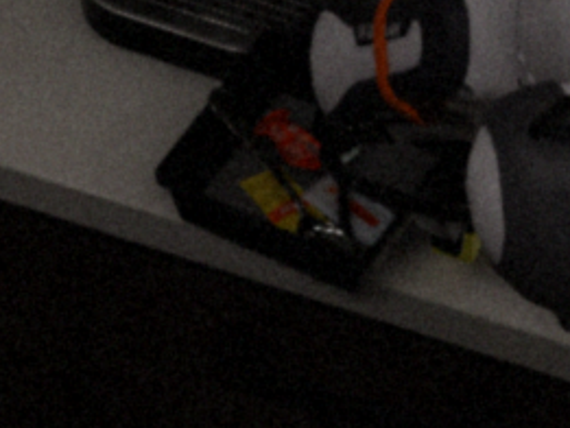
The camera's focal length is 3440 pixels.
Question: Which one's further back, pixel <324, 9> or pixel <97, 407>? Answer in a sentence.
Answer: The farther one is pixel <97, 407>.

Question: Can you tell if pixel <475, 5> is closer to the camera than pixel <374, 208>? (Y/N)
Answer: Y.

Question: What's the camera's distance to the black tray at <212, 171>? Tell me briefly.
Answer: Estimated at 2.45 m.

